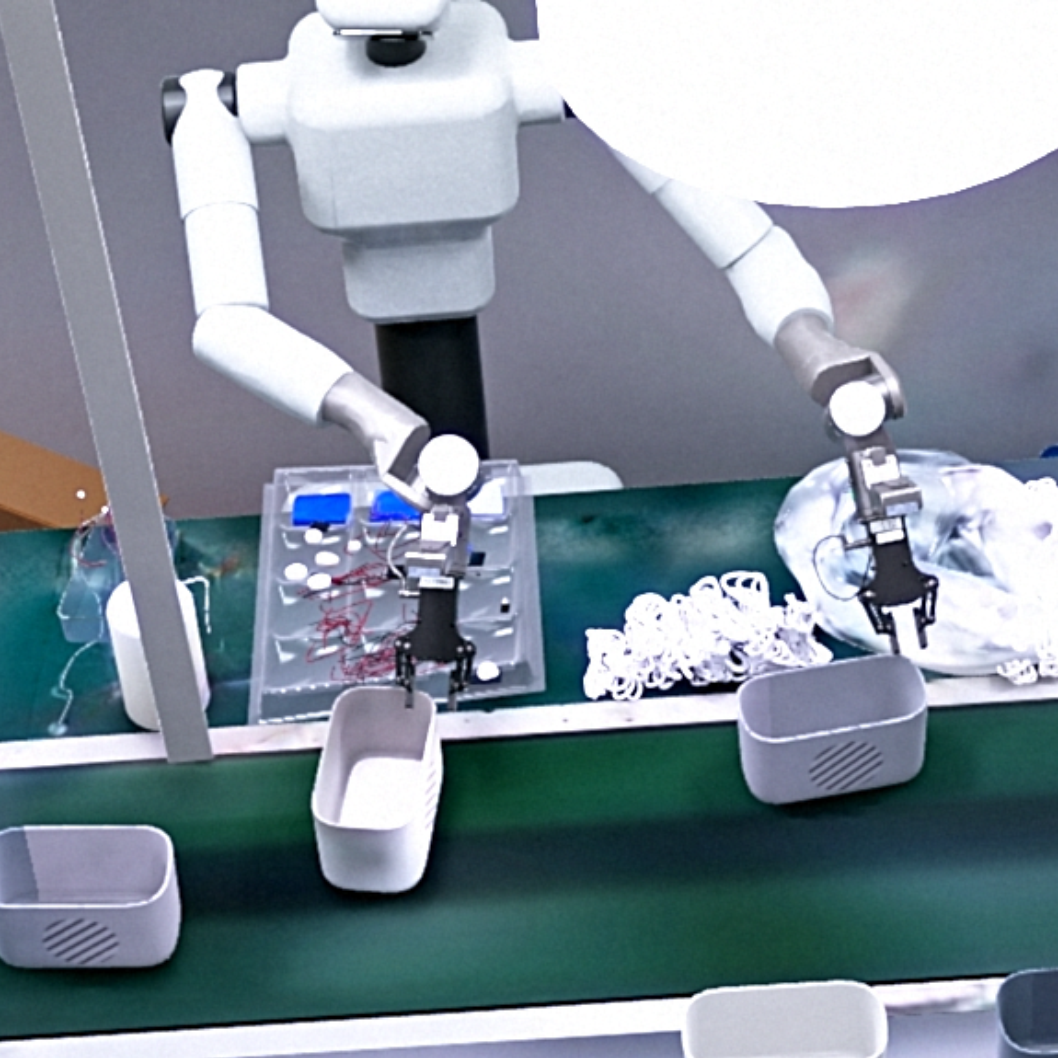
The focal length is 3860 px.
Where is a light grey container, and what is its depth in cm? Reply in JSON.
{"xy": [72, 900], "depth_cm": 430.6}
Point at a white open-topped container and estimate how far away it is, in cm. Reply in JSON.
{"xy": [387, 795], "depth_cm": 437.3}
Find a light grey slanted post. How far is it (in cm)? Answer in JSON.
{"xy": [48, 103], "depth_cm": 371.5}
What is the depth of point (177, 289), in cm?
611.8
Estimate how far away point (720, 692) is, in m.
4.440
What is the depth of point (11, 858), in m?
4.267
